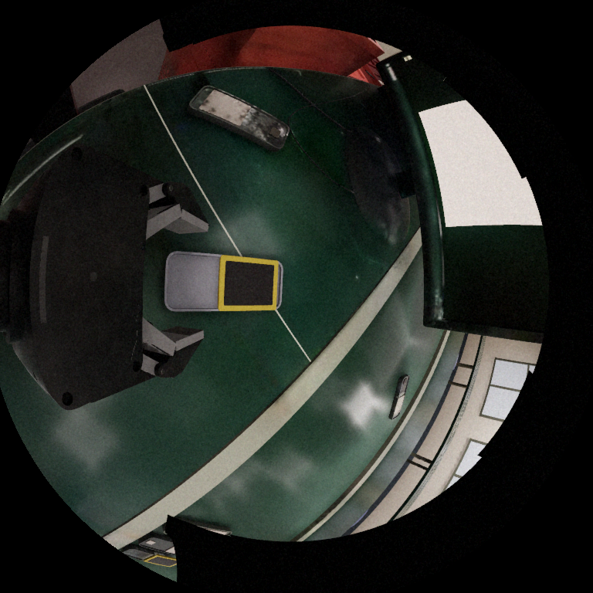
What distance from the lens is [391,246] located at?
14.34 inches

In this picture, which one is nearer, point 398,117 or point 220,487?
point 220,487

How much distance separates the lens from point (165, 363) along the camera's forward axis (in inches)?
3.98

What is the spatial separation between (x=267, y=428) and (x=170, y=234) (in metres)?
0.24

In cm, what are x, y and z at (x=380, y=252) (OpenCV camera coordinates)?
(14.4, -7.6, 34.2)

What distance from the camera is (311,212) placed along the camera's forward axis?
0.819 feet

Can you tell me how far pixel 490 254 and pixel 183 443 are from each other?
0.44m

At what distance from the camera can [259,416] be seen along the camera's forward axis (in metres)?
0.22

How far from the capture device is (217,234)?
0.610ft

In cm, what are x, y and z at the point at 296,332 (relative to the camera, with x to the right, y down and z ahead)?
(0.0, 4.2, 24.8)

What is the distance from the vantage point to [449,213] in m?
0.23

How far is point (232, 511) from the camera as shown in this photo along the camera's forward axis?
200 mm

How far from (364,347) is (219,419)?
0.24 meters

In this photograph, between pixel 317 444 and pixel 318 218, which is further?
pixel 317 444

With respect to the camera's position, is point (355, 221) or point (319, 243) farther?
point (355, 221)

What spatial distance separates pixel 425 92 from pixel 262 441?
568mm

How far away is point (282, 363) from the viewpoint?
0.783 feet
